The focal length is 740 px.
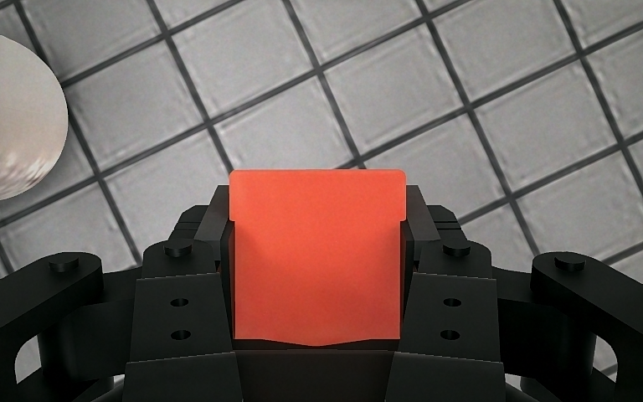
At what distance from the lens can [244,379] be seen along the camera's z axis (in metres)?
0.094

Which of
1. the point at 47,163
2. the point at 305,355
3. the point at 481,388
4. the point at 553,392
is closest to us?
the point at 481,388

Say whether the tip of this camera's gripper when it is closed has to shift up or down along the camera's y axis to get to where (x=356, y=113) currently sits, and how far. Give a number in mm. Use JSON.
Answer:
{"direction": "up", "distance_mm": 41}

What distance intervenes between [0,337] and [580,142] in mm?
235

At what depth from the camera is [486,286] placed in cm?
10.5

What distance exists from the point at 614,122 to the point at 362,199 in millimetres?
175

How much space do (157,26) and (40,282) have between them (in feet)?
0.620

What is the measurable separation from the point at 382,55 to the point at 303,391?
8.35 inches

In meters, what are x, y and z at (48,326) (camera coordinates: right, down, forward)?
(-0.042, 0.019, 0.114)

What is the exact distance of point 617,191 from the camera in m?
0.286

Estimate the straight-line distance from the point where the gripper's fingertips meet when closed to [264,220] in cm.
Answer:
2.6

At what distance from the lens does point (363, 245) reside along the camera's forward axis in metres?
0.147

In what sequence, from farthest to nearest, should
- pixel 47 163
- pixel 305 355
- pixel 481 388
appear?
pixel 47 163 > pixel 305 355 > pixel 481 388

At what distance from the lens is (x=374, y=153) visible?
0.287 metres

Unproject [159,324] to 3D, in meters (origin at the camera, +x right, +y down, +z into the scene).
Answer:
(-0.021, 0.016, 0.095)

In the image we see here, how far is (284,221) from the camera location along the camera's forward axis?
14.7 cm

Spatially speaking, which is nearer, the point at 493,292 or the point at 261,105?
the point at 493,292

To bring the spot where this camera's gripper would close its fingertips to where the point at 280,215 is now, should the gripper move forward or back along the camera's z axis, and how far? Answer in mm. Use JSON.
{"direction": "back", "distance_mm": 23}

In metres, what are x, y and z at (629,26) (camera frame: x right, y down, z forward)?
(0.118, -0.067, 0.284)

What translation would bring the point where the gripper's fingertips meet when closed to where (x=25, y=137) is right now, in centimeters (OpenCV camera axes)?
(-9.9, -2.9, 8.1)

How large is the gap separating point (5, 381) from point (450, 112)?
0.212 meters

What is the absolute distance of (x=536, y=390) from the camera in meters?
0.127

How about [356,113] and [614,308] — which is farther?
[356,113]

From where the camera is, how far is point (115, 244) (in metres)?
0.290

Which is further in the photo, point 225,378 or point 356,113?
point 356,113

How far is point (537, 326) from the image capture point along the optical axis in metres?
0.123

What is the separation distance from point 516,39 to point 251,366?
22.3 centimetres
